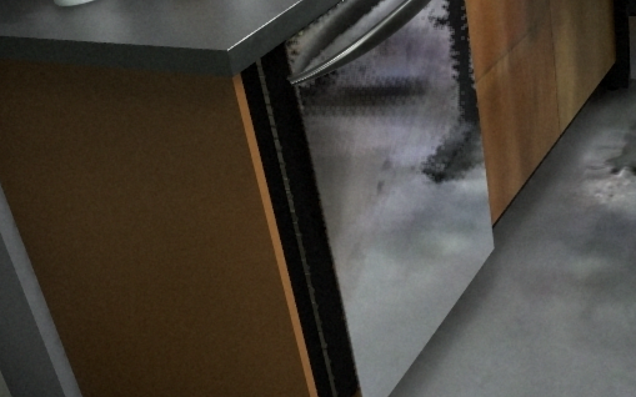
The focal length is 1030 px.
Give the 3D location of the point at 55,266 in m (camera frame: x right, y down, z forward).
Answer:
(-0.475, 0.123, 1.883)

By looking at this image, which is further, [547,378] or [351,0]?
[547,378]

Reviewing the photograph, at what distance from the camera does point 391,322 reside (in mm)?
1832

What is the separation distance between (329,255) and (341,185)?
0.11 metres

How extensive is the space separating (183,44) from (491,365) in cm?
96.4

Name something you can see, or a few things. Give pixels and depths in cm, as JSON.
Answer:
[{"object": "dishwasher door", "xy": [346, 161], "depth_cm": 163.2}]

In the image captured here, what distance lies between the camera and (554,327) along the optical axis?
2.08 metres

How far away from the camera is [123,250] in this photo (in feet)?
5.74

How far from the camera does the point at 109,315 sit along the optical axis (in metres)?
1.87

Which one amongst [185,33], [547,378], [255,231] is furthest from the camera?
[547,378]

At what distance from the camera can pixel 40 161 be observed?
68.51 inches

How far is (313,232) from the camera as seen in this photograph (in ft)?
5.35

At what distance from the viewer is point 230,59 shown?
4.490 ft

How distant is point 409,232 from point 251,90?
1.574 ft

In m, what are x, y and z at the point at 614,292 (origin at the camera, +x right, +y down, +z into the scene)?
(0.617, 0.197, 2.139)

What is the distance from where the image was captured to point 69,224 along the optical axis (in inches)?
70.51

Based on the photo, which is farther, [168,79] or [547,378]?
[547,378]

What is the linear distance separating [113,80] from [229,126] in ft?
0.69
